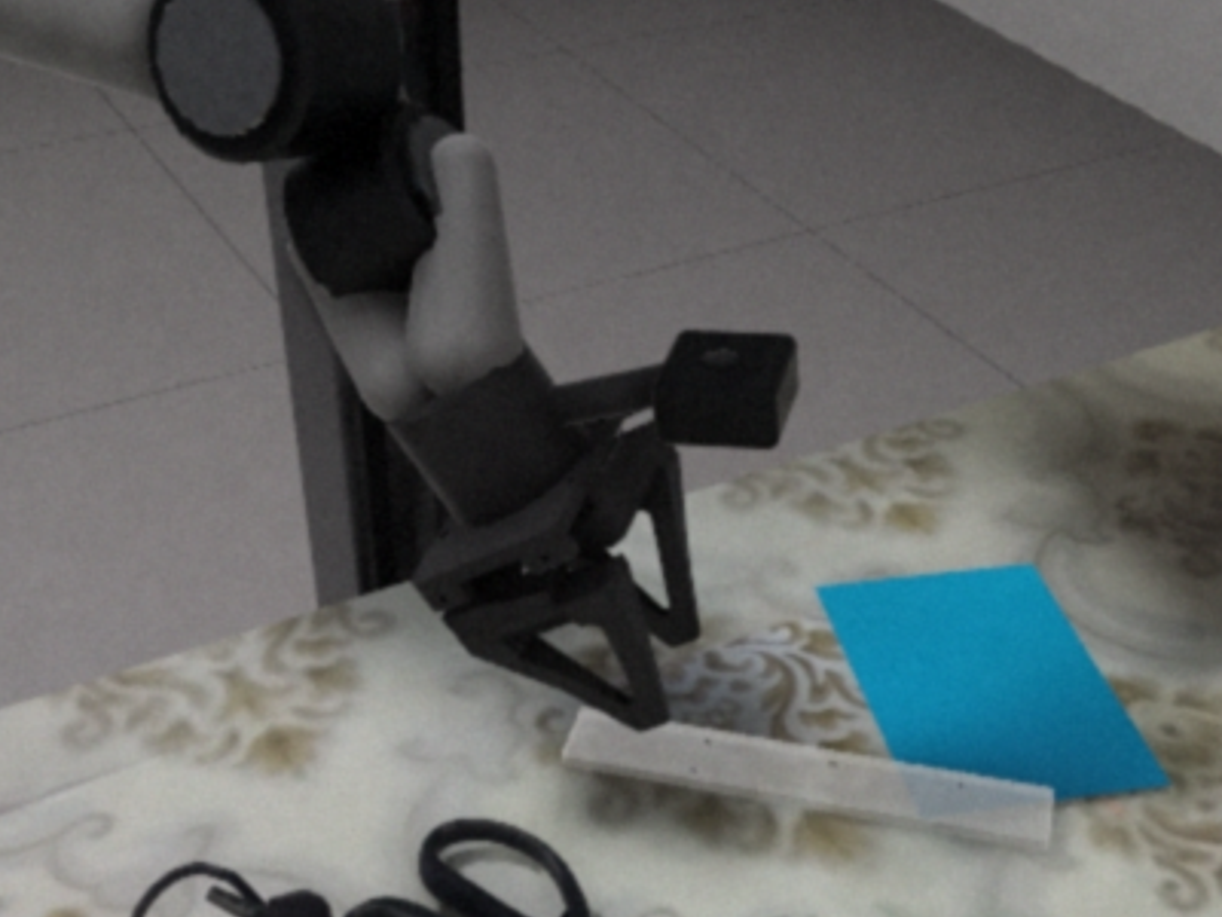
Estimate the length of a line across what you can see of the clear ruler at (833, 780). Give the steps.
Actual size ≈ 19.1 cm
Opposite edges: (568, 734), (1050, 819)
Size in pixels = √((1050 - 568)² + (819 - 734)²) = 489 px
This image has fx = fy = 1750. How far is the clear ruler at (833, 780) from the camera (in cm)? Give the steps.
Distance = focal length × actual size / size in pixels = 1750 × 19.1 / 489 = 68.4 cm
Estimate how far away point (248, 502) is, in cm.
209.6
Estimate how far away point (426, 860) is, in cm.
62.9
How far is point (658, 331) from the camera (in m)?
2.446
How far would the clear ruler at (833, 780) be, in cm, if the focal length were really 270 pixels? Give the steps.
Distance = focal length × actual size / size in pixels = 270 × 19.1 / 489 = 10.5 cm
